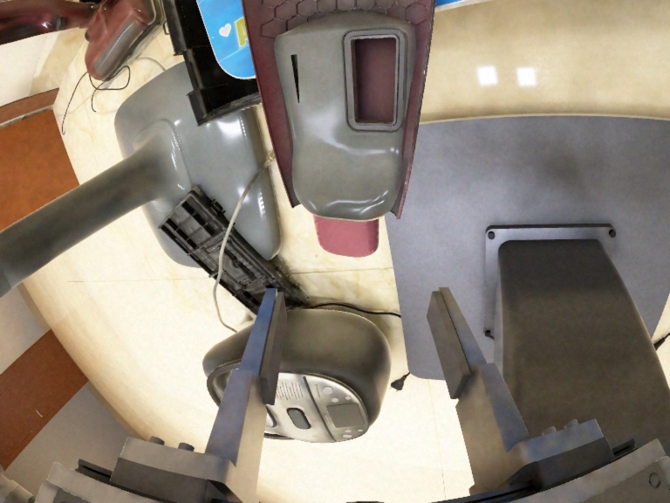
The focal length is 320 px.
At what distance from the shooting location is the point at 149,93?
0.487m

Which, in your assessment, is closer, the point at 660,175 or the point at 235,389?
the point at 235,389

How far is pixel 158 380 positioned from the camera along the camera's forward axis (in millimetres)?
1472

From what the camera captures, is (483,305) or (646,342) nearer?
(646,342)

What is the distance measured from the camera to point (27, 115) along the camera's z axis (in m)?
0.647

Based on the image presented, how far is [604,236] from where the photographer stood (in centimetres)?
32.4

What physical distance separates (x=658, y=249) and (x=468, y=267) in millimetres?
312

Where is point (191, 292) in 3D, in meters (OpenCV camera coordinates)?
(-0.402, 0.116, 0.832)

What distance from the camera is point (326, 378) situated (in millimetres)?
459

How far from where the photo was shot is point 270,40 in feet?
0.490

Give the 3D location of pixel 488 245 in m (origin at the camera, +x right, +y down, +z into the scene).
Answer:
(0.211, -0.008, 0.405)

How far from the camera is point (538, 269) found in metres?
0.318

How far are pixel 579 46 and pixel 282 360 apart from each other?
62.4 cm

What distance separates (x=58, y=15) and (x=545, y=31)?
834 mm

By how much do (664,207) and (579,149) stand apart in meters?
0.167

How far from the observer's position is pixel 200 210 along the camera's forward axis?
53.2cm

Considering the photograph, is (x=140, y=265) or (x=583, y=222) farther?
(x=140, y=265)

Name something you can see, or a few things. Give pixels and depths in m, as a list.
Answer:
- vacuum casing (305, 66): 0.150 m
- power cord (265, 164): 0.489 m
